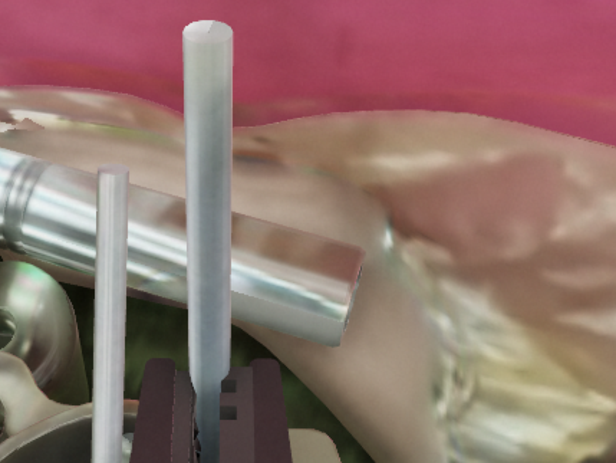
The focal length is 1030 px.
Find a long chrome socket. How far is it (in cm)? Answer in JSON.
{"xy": [16, 217], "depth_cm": 23.9}
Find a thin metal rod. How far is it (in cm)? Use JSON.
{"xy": [201, 219], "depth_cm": 10.9}
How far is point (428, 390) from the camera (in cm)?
23.2
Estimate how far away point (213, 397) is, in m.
0.13
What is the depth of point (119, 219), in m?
0.15
